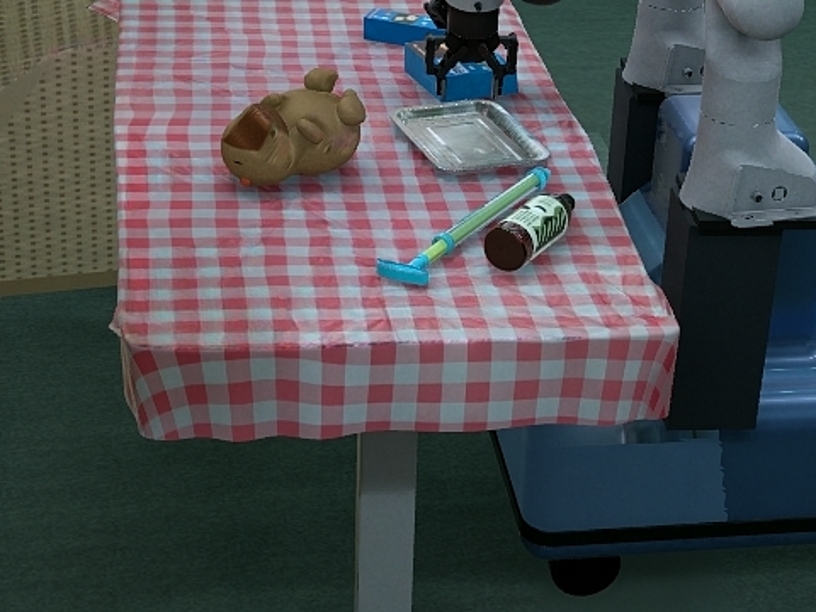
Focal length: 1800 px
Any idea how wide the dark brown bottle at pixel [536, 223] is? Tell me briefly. Around 6 centimetres, I'd say.
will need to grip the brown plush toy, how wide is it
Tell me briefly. 14 centimetres
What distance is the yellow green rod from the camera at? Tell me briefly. Roughly 236 centimetres.
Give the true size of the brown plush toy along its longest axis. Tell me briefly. Somewhere around 21 centimetres.
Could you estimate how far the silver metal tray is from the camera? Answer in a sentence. It's roughly 282 centimetres from the lens.
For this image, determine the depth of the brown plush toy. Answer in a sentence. It's roughly 256 centimetres from the lens.
